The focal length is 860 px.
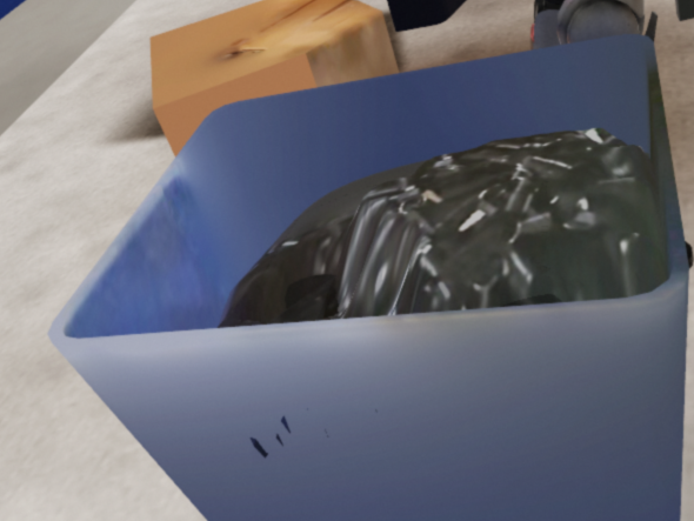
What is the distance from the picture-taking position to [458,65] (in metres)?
0.98

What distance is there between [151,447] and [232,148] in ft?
1.40

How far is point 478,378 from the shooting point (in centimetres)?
65.3

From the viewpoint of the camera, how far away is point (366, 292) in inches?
32.38

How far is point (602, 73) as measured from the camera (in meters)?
0.94

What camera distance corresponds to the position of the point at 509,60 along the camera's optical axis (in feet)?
3.16

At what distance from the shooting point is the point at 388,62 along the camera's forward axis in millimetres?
1642

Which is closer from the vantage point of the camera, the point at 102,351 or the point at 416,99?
the point at 102,351

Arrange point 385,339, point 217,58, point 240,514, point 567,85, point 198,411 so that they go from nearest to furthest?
1. point 385,339
2. point 198,411
3. point 240,514
4. point 567,85
5. point 217,58

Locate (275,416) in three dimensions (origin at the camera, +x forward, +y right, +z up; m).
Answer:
(0.745, -0.061, -0.135)

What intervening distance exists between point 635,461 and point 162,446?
0.43m

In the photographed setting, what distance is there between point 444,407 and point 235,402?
0.599ft

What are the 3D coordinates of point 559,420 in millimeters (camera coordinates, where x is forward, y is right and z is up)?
(665, 166, -125)

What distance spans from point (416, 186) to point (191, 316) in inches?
11.69

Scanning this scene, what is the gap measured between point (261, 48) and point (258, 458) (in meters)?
1.01

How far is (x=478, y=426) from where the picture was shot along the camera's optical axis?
0.69 metres

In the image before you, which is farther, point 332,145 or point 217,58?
point 217,58

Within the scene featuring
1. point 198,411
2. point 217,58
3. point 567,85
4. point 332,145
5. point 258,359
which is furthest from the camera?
point 217,58

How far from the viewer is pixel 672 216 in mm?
633

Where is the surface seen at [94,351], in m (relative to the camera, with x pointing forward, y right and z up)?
(0.738, -0.213, -0.077)

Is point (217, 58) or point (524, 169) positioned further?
point (217, 58)

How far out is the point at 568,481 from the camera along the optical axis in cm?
71.6

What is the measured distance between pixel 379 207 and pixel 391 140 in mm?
226
